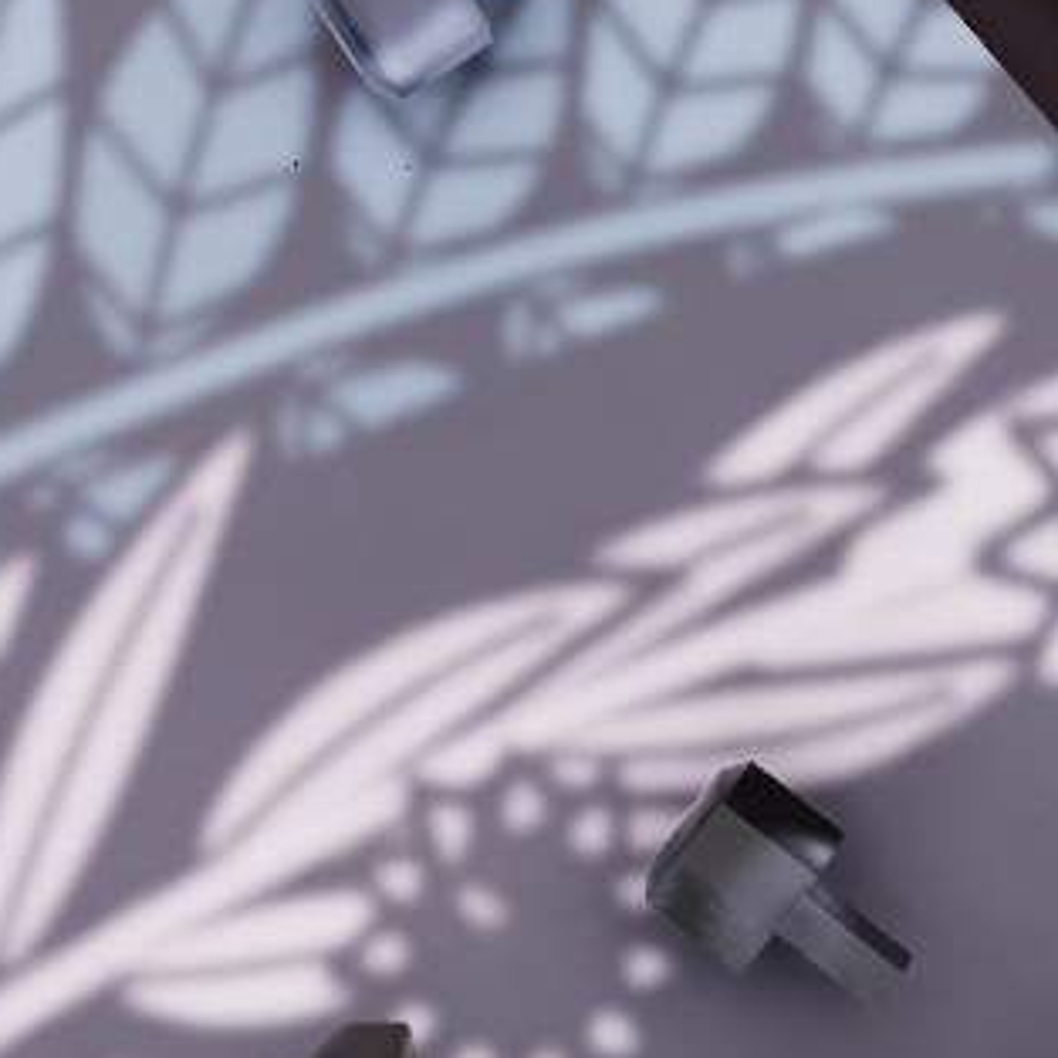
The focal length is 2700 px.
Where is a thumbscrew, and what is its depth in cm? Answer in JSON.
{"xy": [779, 843], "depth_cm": 14.6}
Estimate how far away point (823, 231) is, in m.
0.162
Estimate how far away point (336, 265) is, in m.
0.162
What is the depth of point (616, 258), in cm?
16.2
